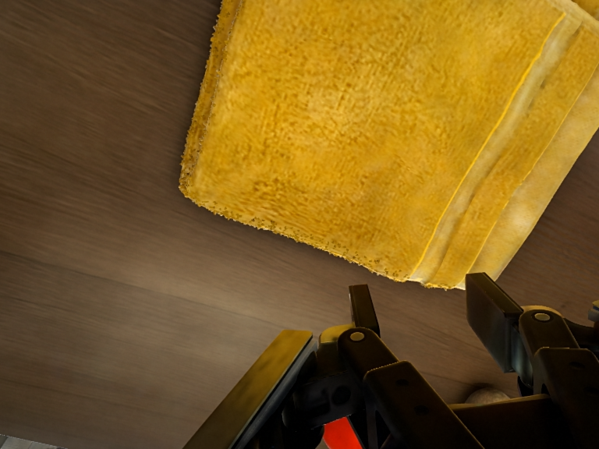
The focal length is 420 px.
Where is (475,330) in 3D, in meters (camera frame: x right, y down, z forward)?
(0.068, 0.041, 0.156)

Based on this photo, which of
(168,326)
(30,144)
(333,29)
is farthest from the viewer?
(168,326)

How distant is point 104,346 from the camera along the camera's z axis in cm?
27.5

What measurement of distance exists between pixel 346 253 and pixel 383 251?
0.019 metres

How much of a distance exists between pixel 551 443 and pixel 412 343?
0.667ft

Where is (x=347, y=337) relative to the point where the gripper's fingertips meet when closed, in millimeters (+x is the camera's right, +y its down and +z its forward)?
(-34, 2, -46)

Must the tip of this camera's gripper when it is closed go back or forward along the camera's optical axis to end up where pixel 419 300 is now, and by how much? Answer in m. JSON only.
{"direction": "forward", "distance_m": 0.093}

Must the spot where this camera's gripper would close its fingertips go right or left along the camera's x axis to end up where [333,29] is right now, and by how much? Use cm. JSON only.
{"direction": "left", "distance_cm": 3.4}

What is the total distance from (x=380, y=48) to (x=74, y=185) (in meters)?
0.168

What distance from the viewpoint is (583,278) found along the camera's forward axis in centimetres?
25.1

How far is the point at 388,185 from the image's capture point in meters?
0.199

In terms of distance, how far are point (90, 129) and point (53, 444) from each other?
0.792 feet

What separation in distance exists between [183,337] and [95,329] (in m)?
0.053

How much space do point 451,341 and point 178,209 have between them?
0.638ft

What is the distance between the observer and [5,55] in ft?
0.655

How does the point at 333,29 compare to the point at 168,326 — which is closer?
the point at 333,29

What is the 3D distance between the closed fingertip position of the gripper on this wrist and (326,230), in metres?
0.065

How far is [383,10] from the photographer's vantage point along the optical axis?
16.2 cm

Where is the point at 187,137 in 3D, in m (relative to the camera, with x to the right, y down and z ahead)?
(-0.054, -0.043, 0.210)

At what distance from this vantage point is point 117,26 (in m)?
0.193

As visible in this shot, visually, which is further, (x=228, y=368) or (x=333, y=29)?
(x=228, y=368)

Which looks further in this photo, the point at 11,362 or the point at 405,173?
the point at 11,362

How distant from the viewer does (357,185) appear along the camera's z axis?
20.5 centimetres

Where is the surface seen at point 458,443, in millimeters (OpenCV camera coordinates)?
(28, 39, 72)

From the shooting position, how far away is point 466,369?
0.937ft

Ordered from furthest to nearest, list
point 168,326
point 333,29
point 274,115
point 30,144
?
point 168,326, point 30,144, point 274,115, point 333,29

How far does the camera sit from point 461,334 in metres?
0.271
